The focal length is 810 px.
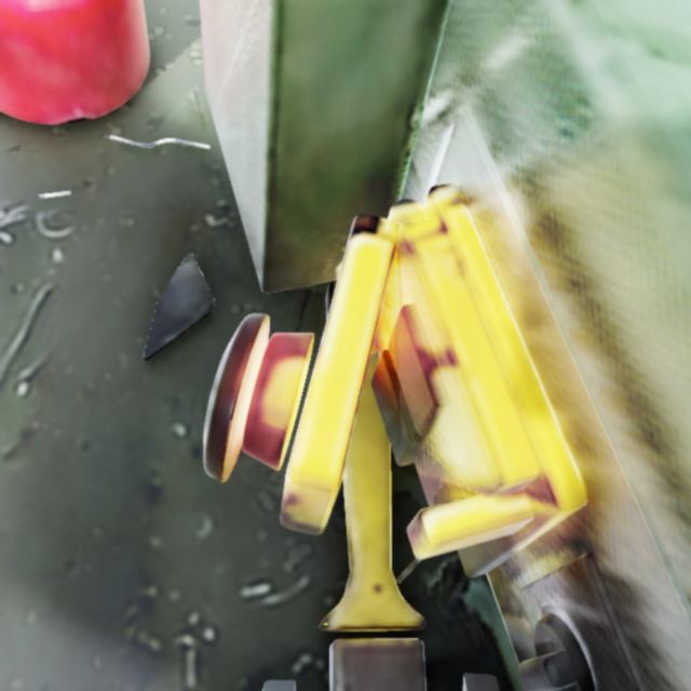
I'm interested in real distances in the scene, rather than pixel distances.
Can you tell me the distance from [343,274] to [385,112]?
4.9cm

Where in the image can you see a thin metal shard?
(176, 307)

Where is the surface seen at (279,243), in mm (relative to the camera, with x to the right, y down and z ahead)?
(-18, -27, 219)

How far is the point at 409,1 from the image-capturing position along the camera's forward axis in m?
0.155

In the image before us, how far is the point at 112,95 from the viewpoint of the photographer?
0.288 metres

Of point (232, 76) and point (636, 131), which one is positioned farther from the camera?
point (232, 76)

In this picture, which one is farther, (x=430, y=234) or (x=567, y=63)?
(x=430, y=234)

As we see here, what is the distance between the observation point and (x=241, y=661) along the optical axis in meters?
0.220

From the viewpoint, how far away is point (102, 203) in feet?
0.912

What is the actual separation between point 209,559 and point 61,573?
0.041 meters

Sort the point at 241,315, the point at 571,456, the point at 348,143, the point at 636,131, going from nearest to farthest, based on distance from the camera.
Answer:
the point at 636,131 → the point at 571,456 → the point at 348,143 → the point at 241,315

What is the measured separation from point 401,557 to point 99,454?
0.094 m

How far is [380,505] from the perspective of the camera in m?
0.233

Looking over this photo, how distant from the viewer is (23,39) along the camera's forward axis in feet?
0.831

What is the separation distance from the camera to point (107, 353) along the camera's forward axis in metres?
0.254

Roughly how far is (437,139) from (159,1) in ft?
0.641

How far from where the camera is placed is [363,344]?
0.148m

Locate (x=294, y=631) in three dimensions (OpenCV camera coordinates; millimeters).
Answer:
(-14, 79, 224)
